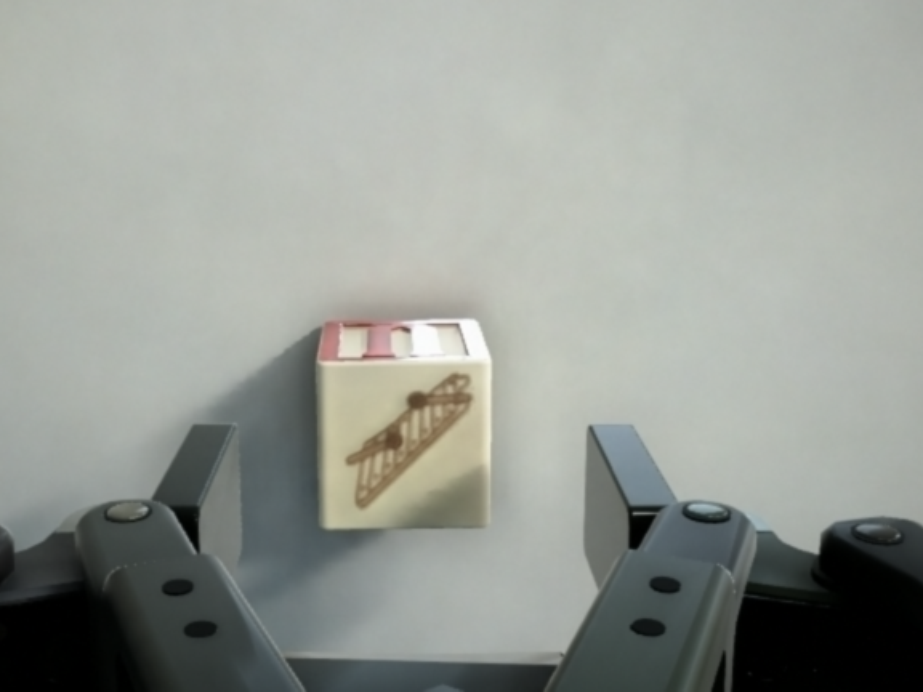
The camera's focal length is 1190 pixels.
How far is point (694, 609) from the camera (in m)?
0.11
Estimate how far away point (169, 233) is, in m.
0.23
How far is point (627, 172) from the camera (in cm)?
22.8
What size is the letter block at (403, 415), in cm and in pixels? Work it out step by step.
True span ≈ 4.0 cm
Edges: (403, 320), (403, 528)
Apparent span = 528 - 320 = 208 px
